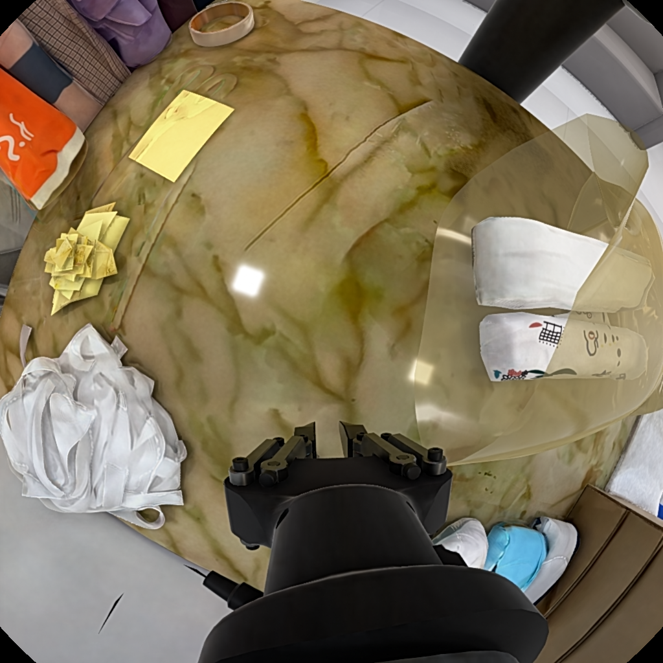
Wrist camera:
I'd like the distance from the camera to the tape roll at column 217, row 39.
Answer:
Roughly 23.9 centimeters.
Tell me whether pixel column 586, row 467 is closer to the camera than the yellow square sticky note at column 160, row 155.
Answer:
No.
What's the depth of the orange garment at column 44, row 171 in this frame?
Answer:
Roughly 17.0 centimeters.
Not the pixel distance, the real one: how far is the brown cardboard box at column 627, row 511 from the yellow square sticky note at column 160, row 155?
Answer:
Roughly 71.7 centimeters.
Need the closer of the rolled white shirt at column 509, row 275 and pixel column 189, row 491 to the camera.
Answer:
The rolled white shirt at column 509, row 275.
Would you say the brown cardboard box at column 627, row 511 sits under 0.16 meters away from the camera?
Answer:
No.
